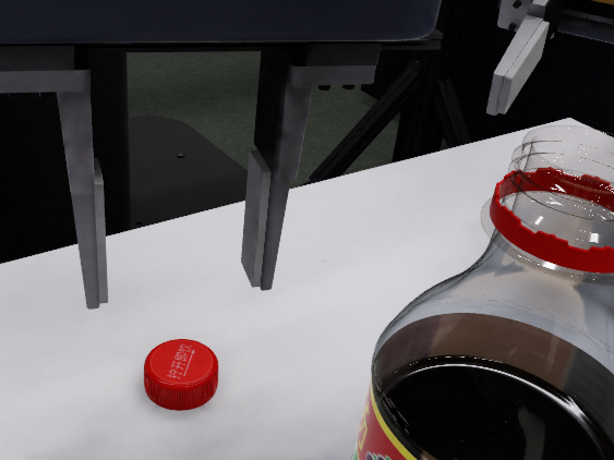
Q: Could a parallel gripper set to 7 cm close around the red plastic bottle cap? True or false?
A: True.
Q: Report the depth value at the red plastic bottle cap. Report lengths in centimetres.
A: 28.3 cm.
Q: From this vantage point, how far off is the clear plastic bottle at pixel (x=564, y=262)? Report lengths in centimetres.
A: 12.5 cm.
